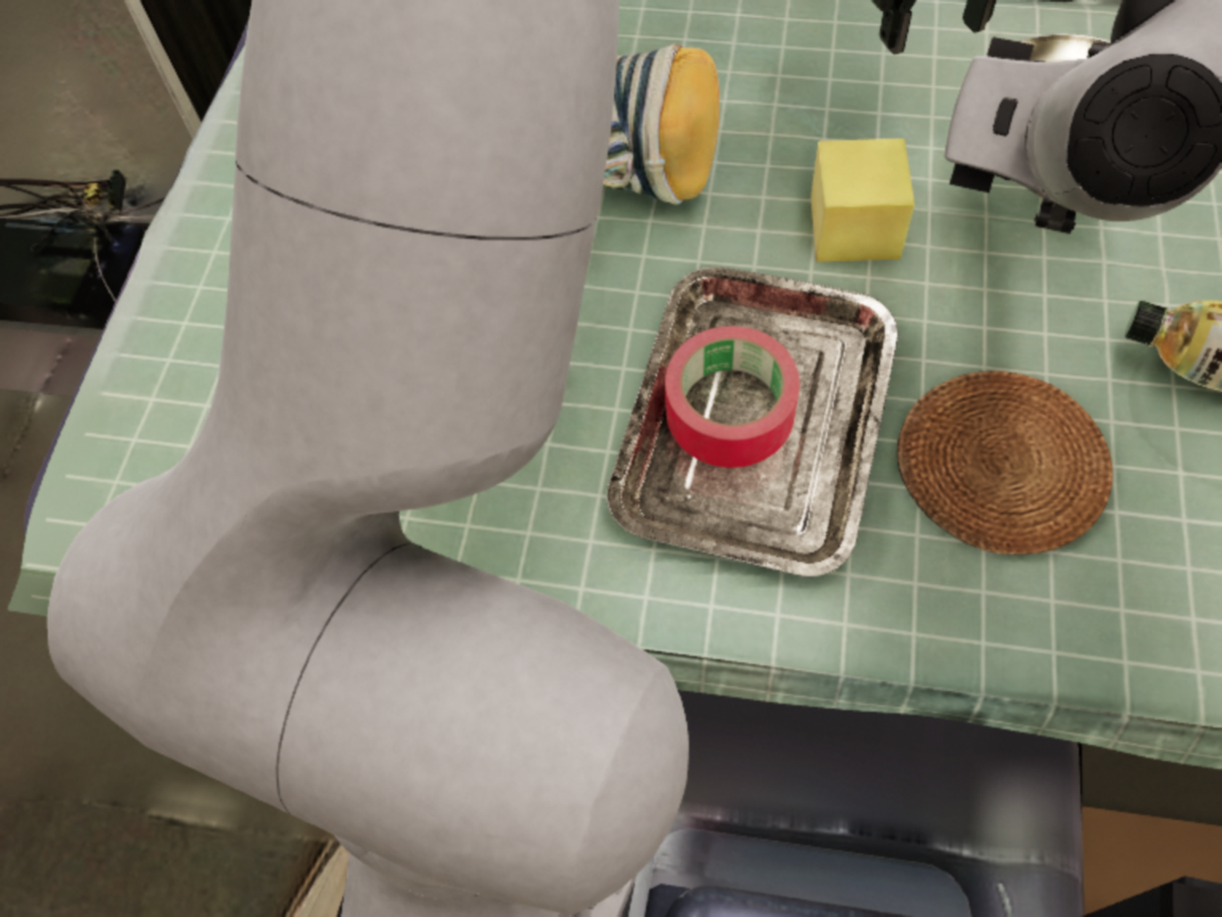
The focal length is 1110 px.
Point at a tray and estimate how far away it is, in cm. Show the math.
Pixel: (812, 513)
Edge pixels: (638, 391), (876, 444)
Size in pixels = √((876 - 638)² + (444 - 391)²) = 244 px
Real size ≈ 18.7 cm
Distance = focal length · real size / size in pixels = 1110 · 18.7 / 244 = 85.1 cm
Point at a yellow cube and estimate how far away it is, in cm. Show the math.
Pixel: (853, 188)
Edge pixels: (861, 140), (864, 259)
Size in pixels = √((864 - 861)² + (259 - 140)²) = 119 px
Real size ≈ 9.7 cm
Distance = focal length · real size / size in pixels = 1110 · 9.7 / 119 = 90.5 cm
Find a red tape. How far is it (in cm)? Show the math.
Pixel: (724, 341)
Edge pixels: (732, 326), (732, 467)
Size in pixels = 467 - 326 = 141 px
Real size ≈ 11.0 cm
Distance = focal length · real size / size in pixels = 1110 · 11.0 / 141 = 86.6 cm
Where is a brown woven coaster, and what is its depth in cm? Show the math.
Pixel: (1022, 484)
Edge pixels: (897, 462), (1112, 462)
Size in pixels = 1112 - 897 = 215 px
Real size ≈ 15.9 cm
Distance = focal length · real size / size in pixels = 1110 · 15.9 / 215 = 82.1 cm
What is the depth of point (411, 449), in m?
0.33
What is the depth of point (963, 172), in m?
0.71
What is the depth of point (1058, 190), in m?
0.57
